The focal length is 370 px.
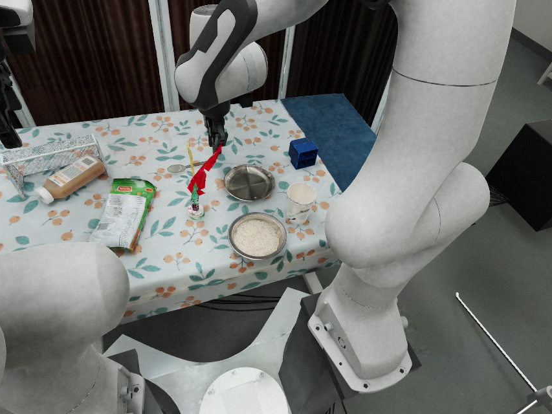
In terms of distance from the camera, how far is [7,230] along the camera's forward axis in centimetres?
83.4

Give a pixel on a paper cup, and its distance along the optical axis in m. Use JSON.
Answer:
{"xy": [302, 193], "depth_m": 0.923}

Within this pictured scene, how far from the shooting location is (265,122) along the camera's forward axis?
1188 millimetres

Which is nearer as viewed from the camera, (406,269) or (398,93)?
(398,93)

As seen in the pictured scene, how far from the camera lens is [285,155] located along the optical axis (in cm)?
109.5

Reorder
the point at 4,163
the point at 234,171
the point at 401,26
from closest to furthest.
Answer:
1. the point at 401,26
2. the point at 4,163
3. the point at 234,171

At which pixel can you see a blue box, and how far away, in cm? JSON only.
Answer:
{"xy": [305, 154], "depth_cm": 104.3}

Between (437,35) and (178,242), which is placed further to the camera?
(178,242)

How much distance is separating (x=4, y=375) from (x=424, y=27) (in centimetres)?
57.4

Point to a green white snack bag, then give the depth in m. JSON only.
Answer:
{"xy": [136, 205], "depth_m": 0.880}

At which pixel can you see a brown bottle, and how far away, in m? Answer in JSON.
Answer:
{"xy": [90, 168], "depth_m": 0.929}

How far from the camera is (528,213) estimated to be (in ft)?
6.585

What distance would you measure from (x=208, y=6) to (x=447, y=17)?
50.9 centimetres

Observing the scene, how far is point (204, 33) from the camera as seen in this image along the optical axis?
57.1 cm

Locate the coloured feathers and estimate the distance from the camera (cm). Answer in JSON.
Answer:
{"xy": [193, 211], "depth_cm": 89.8}

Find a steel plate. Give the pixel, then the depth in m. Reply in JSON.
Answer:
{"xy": [257, 180], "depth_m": 1.014}

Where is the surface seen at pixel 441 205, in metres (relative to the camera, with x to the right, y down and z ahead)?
(0.211, -0.002, 0.465)

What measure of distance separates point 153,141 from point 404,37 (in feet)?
2.794

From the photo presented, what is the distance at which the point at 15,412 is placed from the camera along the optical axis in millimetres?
440

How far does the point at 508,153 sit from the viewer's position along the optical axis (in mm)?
2050

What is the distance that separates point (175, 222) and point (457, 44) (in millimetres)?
718

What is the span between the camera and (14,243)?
815 mm

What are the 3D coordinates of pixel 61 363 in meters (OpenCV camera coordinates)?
(-0.217, 0.159, 0.380)
